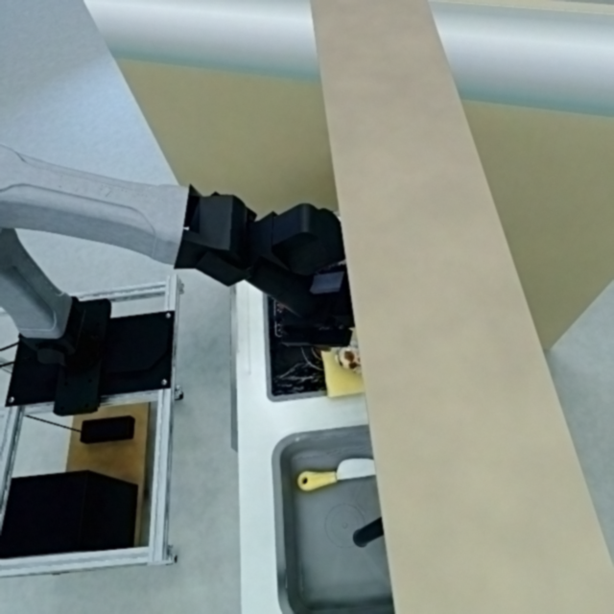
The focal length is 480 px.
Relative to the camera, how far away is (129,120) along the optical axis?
2062mm

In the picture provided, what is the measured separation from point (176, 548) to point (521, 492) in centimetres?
125.7

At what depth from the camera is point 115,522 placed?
113.3 cm

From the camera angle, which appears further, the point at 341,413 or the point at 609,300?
the point at 609,300

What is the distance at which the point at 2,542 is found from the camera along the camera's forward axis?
39.30 inches

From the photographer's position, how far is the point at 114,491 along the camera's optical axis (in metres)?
1.146

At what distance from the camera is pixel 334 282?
52.9cm

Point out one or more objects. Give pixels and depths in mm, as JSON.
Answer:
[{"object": "knife", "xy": [355, 470], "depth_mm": 717}]

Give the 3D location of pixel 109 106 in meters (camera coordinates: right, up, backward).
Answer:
(-0.868, 0.881, -2.116)

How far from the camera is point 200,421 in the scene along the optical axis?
1.429m

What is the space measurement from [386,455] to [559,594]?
99 millimetres

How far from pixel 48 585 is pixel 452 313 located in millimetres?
1448

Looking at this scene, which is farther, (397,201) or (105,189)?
(105,189)

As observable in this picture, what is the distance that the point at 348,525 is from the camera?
0.699 meters

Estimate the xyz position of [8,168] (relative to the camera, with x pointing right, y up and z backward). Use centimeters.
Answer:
(-25.4, 11.8, -40.9)

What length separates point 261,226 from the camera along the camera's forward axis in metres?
0.496

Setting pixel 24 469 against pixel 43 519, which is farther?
pixel 24 469

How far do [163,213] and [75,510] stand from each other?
0.843 metres
